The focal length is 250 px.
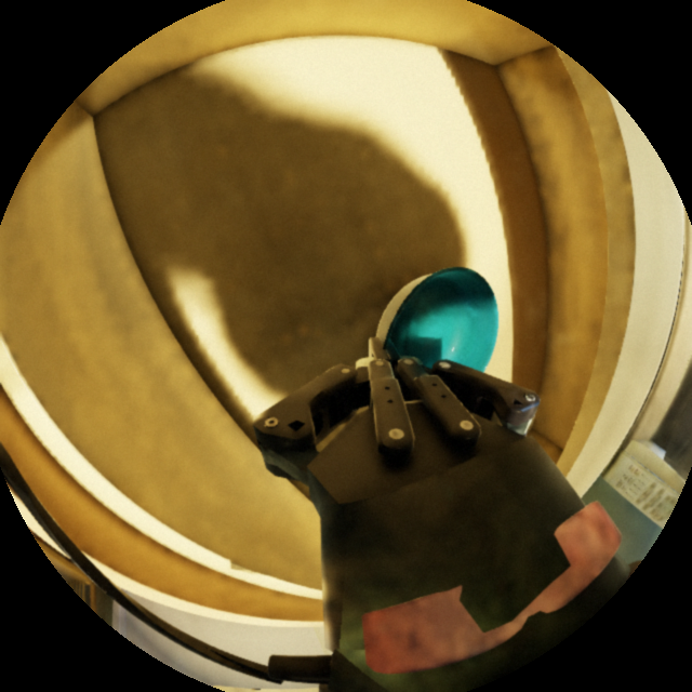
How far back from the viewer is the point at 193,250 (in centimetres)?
14.4

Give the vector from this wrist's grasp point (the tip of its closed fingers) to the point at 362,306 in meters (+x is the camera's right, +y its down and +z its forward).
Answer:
(-0.008, -0.036, 0.034)

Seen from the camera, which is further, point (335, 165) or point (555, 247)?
point (555, 247)

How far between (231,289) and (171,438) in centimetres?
10.9

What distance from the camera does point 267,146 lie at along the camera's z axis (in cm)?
13.6

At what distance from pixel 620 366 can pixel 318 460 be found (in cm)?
23.7

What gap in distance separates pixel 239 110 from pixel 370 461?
229 mm

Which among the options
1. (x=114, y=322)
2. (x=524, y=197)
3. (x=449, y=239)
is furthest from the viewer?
(x=524, y=197)

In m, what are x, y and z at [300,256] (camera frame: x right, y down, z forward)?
(-0.034, -0.066, 0.176)

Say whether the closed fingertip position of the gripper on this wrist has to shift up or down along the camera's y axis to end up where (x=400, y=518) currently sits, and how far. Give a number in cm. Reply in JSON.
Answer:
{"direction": "down", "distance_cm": 2.8}

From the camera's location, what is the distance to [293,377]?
207mm

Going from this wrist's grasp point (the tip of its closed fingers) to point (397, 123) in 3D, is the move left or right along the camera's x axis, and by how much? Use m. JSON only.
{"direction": "right", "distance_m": 0.023}

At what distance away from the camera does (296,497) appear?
0.234m

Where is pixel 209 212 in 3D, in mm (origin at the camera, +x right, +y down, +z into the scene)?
(-94, -92, 140)

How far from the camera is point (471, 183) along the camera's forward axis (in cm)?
20.5

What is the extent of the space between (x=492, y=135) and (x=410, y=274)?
225 millimetres

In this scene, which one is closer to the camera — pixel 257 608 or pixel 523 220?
pixel 257 608

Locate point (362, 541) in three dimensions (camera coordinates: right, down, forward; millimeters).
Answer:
(3, 37, 38)

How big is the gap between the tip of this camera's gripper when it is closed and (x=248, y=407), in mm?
119

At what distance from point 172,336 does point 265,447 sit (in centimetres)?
12.8

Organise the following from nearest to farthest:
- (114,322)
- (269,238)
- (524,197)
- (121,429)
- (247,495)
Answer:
1. (121,429)
2. (114,322)
3. (247,495)
4. (269,238)
5. (524,197)

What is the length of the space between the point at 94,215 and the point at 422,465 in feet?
0.683

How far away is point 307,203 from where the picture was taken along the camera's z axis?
16.3 centimetres

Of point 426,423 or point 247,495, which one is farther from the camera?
point 247,495

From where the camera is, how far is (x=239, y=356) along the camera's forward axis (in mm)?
183

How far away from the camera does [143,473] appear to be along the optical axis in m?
0.066

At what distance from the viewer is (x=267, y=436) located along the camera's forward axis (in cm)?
8.3
